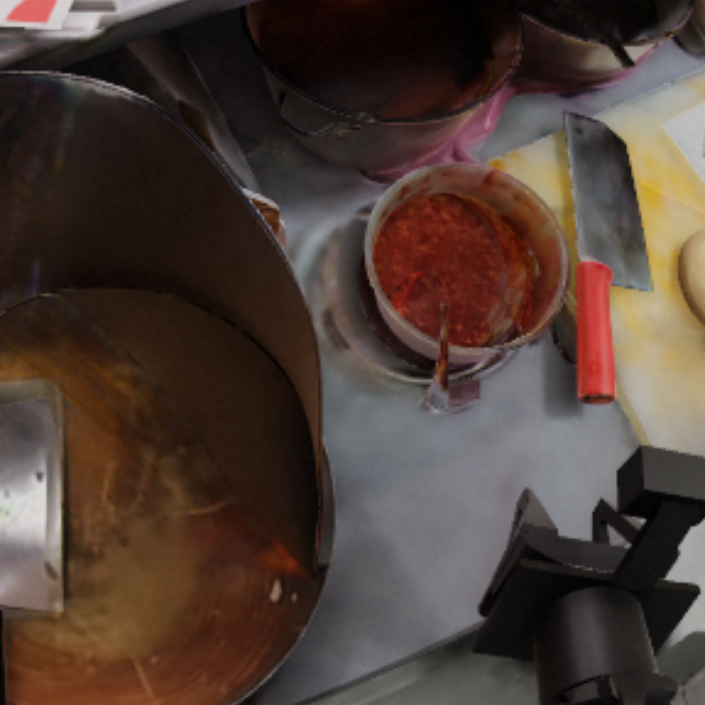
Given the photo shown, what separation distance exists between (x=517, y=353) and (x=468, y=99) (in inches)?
9.26

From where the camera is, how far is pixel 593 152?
2.279ft

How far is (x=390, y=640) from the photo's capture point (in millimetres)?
569

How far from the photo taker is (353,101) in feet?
2.003

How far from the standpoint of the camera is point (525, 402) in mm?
640

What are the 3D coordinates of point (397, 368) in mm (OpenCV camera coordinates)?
(40, 14, 637)

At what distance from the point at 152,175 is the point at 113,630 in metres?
0.319

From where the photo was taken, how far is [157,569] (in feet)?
1.606

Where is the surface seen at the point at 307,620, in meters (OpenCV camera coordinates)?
(-0.027, 0.192, 0.493)

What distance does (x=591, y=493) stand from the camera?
62.1 centimetres

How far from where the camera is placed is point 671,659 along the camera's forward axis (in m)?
1.220

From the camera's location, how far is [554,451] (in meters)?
0.629

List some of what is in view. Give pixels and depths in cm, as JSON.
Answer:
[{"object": "red handled cleaver", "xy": [593, 162], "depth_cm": 69.1}]

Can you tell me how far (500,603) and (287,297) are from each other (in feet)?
0.647
